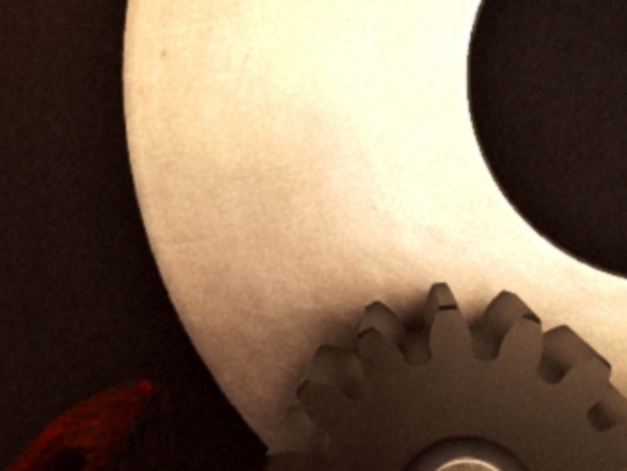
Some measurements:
1. Please tell me whether the gear at pixel (373,411) or the spot at (510,18) is farther from the camera.
The spot at (510,18)
2. what depth is the spot at (572,404) at
Measure in inches.
4.5 inches
3. Please tell me the depth of the spot at (409,306) as seen from the camera. Measure in inches.
5.6 inches
4. Check: the spot at (555,23) nearer than 8.3 inches to camera? Write 1 for yes and 0 for no.
1
5. Tell me the distance between the camera and the spot at (350,192). Measure in inches.
5.5 inches
6. Camera-to-spot at (217,271) range? Measure in inches.
5.6 inches
